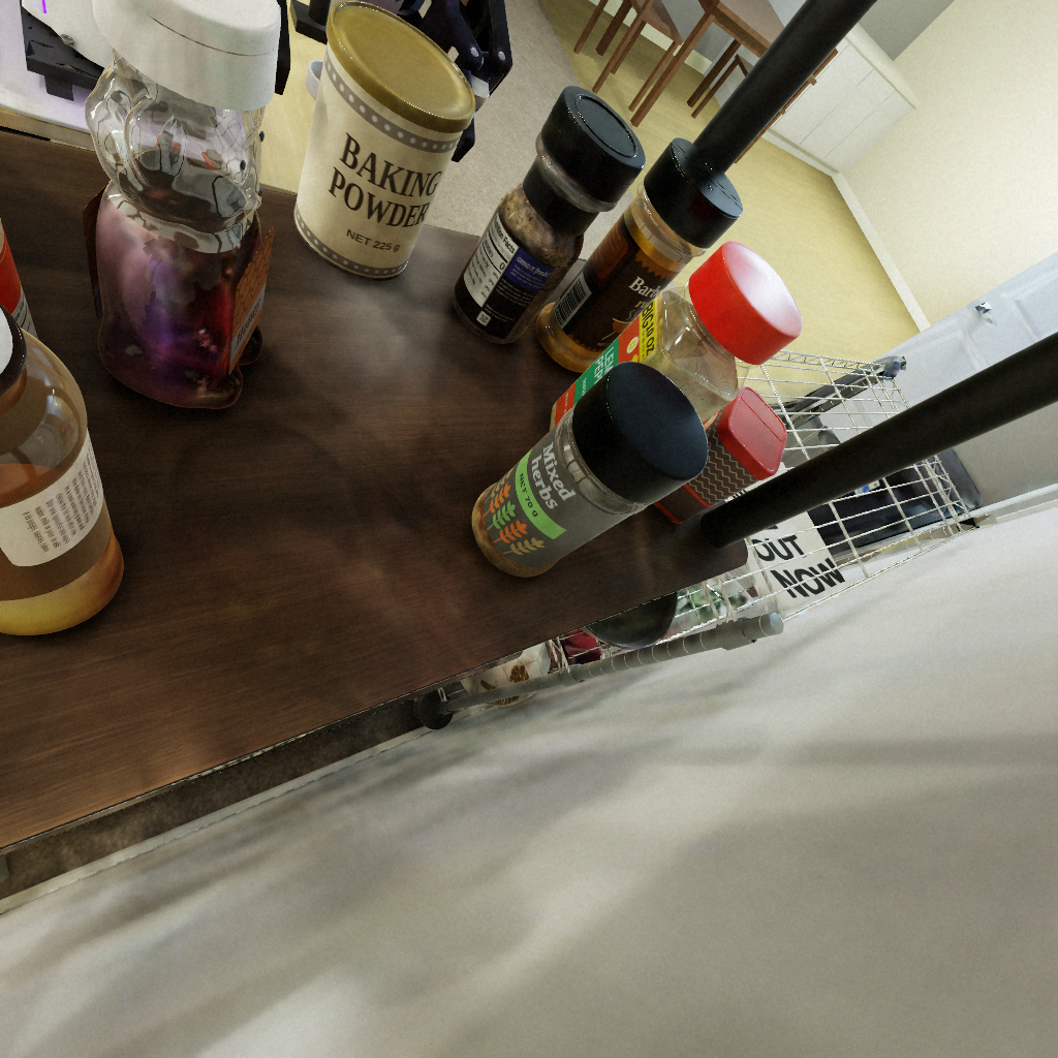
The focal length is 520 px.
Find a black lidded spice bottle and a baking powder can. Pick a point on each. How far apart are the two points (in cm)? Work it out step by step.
Black lidded spice bottle: pixel (548, 225), depth ~ 27.9 cm
Baking powder can: pixel (361, 226), depth ~ 27.8 cm
Offset in the image plane ~ 10.1 cm
Depth offset = 27.9 - 27.8 = 0.1 cm
Straight-line distance = sqrt(offset in the image plane**2 + depth offset**2) = sqrt(10.1**2 + 0.1**2) = 10.1 cm
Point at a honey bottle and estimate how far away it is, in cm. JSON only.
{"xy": [193, 327], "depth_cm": 18.2}
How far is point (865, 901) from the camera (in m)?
0.167
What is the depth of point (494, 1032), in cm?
16.7
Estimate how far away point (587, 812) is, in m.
0.333
